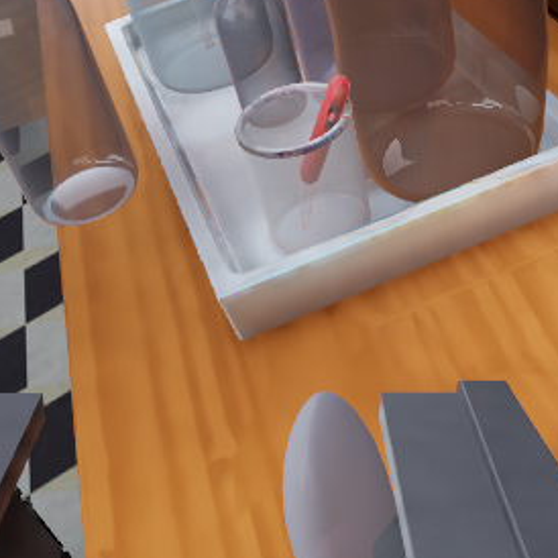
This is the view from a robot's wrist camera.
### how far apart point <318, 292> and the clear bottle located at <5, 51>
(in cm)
16.9

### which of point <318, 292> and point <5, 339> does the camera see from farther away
point <5, 339>

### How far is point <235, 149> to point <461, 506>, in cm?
35.9

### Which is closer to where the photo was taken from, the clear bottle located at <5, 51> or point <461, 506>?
point <461, 506>

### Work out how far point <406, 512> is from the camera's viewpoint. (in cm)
7.0

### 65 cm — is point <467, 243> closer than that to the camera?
Yes

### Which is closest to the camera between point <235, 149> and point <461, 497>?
point <461, 497>

